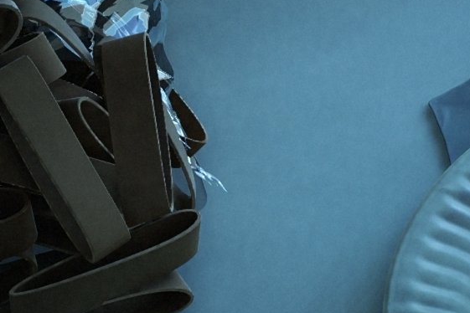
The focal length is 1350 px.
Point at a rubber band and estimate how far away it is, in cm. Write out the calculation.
Pixel: (129, 120)
Opposite edges: (126, 36), (150, 219)
Apparent span = √((150 − 126)² + (219 − 36)²) = 185 px
Actual span ≈ 5.3 cm
Depth = focal length × actual span / apparent span = 1350 × 5.3 / 185 = 38.7 cm
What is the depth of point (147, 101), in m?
0.37
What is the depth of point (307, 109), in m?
0.46
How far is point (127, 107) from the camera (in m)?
0.37
